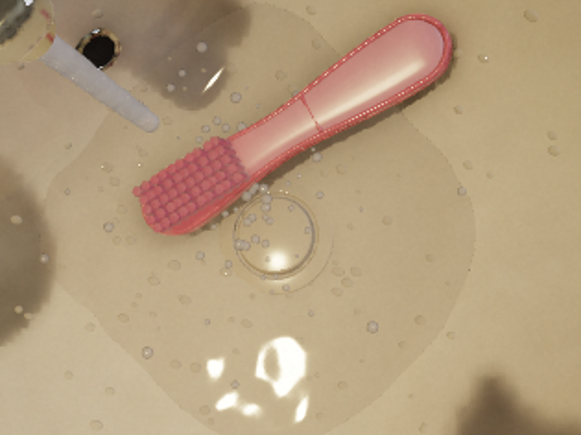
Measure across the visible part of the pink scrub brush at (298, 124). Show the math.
Physical span ≈ 16.9 cm
Opposite edges: (147, 221), (447, 29)
Span in the image = √((447 − 147)² + (221 − 29)²) = 356 px
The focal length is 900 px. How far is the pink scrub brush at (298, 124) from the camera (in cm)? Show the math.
Depth = focal length × physical span / span in the image = 900 × 16.9 / 356 = 42.7 cm
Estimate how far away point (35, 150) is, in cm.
44.6
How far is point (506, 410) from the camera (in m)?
0.390
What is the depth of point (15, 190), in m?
0.450
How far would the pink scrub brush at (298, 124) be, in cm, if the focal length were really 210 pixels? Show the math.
Depth = focal length × physical span / span in the image = 210 × 16.9 / 356 = 10.0 cm
